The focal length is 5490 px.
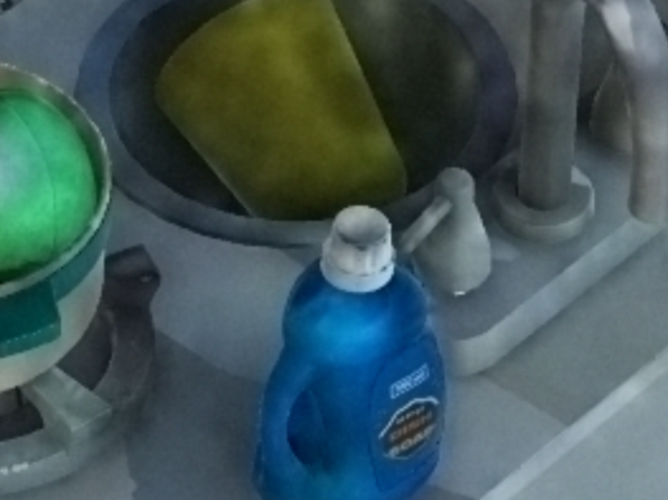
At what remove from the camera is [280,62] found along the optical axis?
206.1cm

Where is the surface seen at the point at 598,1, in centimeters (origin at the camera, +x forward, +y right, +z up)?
(187.4, 9.0, 8.5)

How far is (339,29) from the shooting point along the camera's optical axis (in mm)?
2087

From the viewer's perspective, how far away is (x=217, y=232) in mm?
2016

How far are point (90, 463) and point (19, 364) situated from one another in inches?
2.00

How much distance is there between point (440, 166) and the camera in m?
2.104

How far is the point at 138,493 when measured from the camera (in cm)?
192.6

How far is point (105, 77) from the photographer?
2075 mm

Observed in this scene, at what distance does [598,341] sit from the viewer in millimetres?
1981

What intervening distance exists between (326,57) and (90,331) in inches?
6.24

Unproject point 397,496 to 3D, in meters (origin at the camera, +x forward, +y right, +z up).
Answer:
(1.910, 0.022, -0.086)

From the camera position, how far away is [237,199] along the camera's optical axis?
2.122 metres
